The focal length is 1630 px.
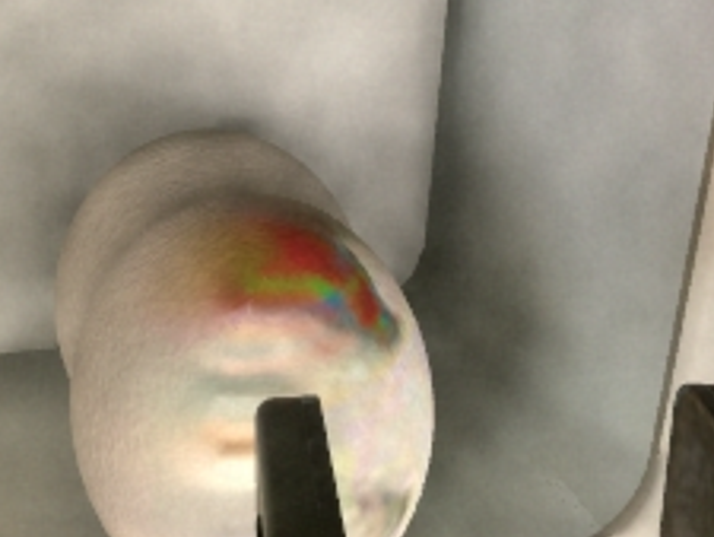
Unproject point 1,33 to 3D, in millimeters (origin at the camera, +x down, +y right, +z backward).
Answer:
(-43, -65, -297)

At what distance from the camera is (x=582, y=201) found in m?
0.297

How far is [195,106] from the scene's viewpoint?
315 millimetres

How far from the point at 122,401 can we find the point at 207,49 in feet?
0.279

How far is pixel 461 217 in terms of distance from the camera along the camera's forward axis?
0.342m

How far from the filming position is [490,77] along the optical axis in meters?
0.321

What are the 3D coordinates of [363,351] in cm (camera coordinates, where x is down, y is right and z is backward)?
(1.3, 0.1, -25.3)

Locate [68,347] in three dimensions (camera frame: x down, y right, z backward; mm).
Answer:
(15, -53, -296)

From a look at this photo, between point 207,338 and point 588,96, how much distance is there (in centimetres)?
8.5

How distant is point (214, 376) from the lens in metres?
0.246

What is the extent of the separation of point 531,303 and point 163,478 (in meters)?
0.097

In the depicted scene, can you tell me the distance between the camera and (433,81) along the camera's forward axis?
1.080 ft

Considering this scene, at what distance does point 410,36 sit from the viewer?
32.0 centimetres

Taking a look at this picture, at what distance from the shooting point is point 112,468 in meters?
0.257

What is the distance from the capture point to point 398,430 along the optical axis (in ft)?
0.850

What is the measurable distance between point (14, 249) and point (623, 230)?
11.8 centimetres

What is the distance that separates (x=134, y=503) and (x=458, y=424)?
90 mm

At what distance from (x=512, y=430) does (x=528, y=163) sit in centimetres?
5.1
